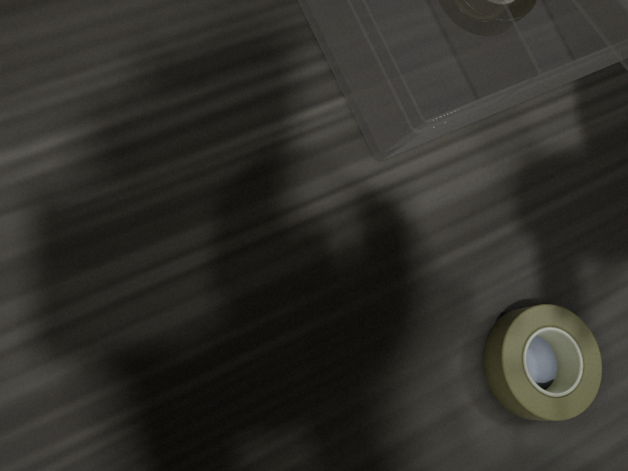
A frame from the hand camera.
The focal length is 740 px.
**Which one is deeper in the image, the point at (192,428) or the point at (622,375)?**
The point at (622,375).

**Please tell me whether the point at (178,457) or the point at (562,143) is farther from the camera.**
The point at (562,143).

**Depth of the pale yellow tape roll at (549,381) from the viewer?**
37.3 cm.

**The point at (490,415): less than 16 cm from camera? True or false?**
False.

**How long would a straight line from the pale yellow tape roll at (549,381) to the point at (562,143) be?**
12.9 cm.

**For this image, determine the depth of the point at (186,15).**
35.5 cm.

**the depth at the point at (307,65)?**
36.9 cm.

